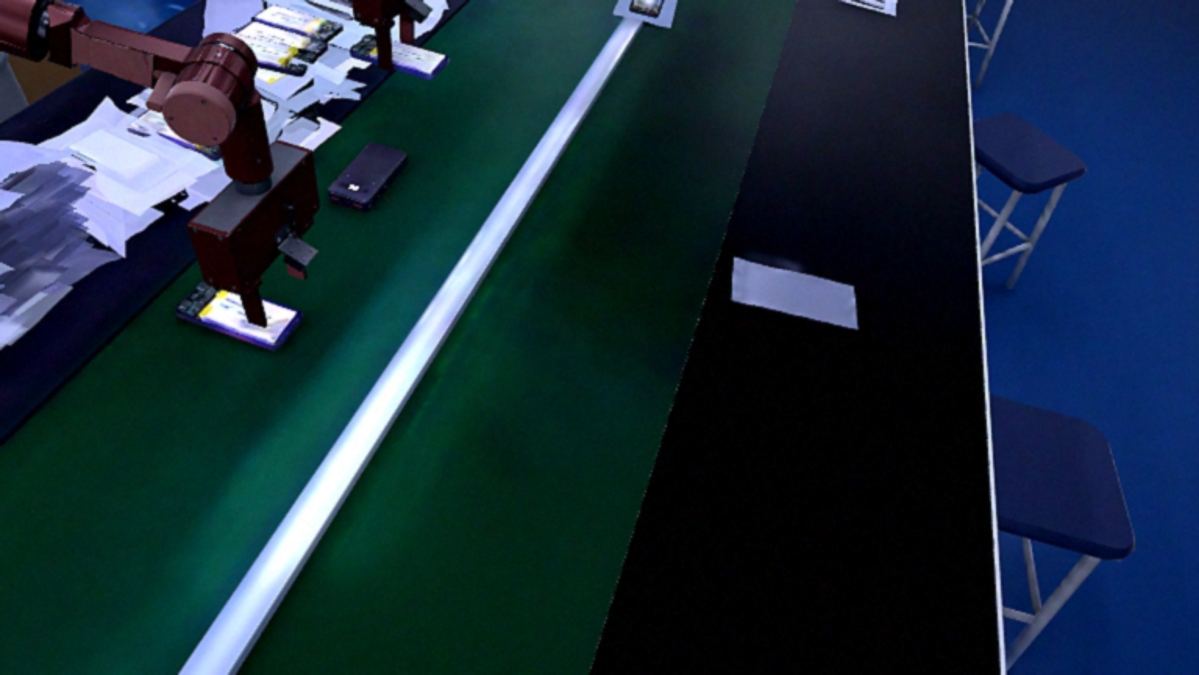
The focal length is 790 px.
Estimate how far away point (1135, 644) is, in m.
1.672
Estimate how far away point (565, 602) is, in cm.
80.2
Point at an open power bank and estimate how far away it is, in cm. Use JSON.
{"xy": [431, 66], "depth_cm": 119.4}
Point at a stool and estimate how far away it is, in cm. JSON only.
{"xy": [1068, 508], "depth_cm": 131.2}
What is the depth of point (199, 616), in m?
0.738
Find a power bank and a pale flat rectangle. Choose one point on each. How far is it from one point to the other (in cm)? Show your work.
Power bank: pixel (369, 177), depth: about 116.9 cm
Pale flat rectangle: pixel (825, 303), depth: about 115.4 cm
Difference in the image plane: about 70.0 cm
Depth difference = 116.9 - 115.4 = 1.5 cm
Distance = sqrt(difference in the image plane^2 + depth difference^2) = sqrt(70.0^2 + 1.5^2) = 70.0 cm
